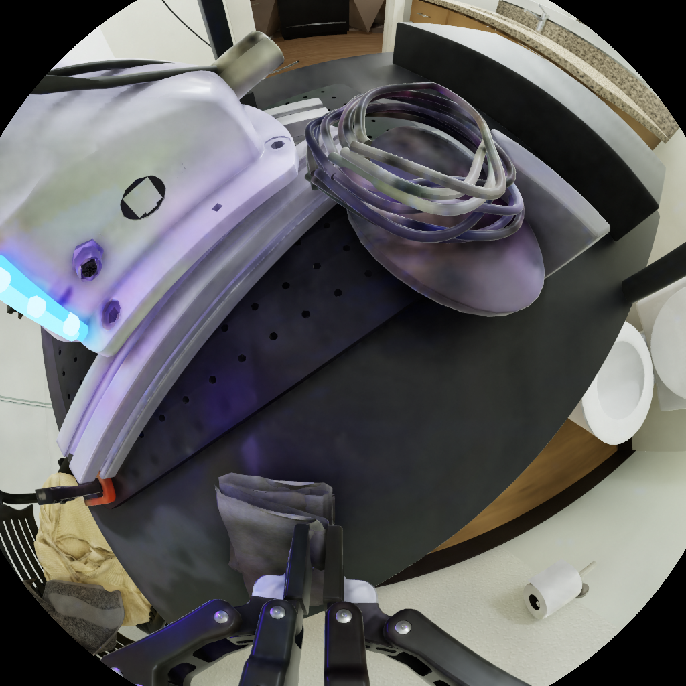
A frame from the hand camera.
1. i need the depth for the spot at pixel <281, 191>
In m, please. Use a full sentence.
The spot at pixel <281, 191> is at a depth of 0.15 m.
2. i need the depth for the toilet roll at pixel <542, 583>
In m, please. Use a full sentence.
The toilet roll at pixel <542, 583> is at a depth of 0.31 m.
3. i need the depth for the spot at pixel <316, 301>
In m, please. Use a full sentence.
The spot at pixel <316, 301> is at a depth of 0.18 m.
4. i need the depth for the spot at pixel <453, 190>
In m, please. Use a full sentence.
The spot at pixel <453, 190> is at a depth of 0.10 m.
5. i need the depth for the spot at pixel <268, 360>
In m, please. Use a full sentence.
The spot at pixel <268, 360> is at a depth of 0.17 m.
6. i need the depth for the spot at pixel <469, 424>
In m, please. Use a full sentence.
The spot at pixel <469, 424> is at a depth of 0.17 m.
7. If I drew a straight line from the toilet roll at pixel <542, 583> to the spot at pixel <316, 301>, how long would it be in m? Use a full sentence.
Between the toilet roll at pixel <542, 583> and the spot at pixel <316, 301>, the distance is 0.71 m.
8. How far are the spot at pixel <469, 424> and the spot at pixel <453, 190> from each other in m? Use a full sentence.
Between the spot at pixel <469, 424> and the spot at pixel <453, 190>, the distance is 0.15 m.
